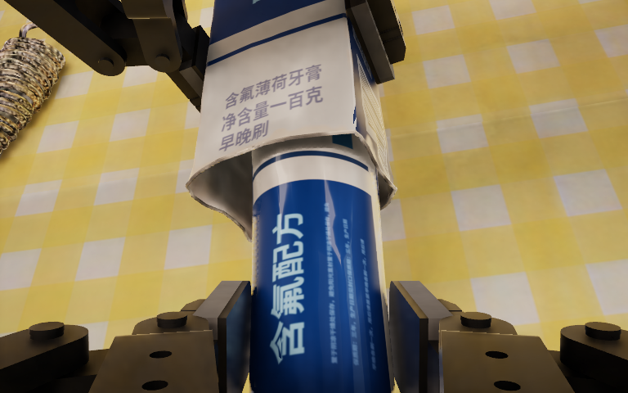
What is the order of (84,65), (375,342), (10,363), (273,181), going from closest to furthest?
1. (10,363)
2. (375,342)
3. (273,181)
4. (84,65)

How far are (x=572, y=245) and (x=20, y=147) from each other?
1.214ft

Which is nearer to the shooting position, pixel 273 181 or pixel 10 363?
pixel 10 363

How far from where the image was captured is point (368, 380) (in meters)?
0.113

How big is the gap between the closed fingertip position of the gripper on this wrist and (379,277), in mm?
19

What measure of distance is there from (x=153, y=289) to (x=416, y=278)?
14.6cm

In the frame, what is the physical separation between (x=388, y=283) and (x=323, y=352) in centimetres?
17.1

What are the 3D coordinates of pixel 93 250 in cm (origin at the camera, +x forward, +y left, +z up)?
(33.0, 13.3, -3.3)

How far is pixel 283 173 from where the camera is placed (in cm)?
14.9

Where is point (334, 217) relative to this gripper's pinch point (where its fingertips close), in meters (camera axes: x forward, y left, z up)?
(0.008, -0.004, 0.026)

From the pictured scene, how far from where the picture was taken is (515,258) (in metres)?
0.275

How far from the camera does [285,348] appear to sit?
11.6cm

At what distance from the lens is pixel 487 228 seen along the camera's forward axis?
11.31 inches

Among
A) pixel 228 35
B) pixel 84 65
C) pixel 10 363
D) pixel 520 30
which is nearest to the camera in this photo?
pixel 10 363

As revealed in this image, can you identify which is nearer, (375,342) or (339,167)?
(375,342)

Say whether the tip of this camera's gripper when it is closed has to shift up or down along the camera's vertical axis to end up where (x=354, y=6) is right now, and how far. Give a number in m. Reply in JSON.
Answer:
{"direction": "up", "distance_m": 0.091}

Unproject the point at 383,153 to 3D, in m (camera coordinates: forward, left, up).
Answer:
(0.178, -0.023, 0.014)

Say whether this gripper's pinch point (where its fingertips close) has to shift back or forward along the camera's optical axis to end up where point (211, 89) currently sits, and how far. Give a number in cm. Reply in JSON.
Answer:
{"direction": "forward", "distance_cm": 5.2}

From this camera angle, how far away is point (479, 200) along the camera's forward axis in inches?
11.74

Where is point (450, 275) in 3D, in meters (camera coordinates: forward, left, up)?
(0.276, -0.069, -0.040)

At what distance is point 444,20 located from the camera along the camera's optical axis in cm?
38.8

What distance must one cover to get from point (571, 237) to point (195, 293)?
19.9 cm

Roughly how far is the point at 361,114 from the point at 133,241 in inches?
8.54

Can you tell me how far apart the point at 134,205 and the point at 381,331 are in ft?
0.841

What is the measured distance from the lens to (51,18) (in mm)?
169

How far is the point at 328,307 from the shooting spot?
120 millimetres

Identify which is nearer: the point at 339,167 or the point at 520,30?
the point at 339,167
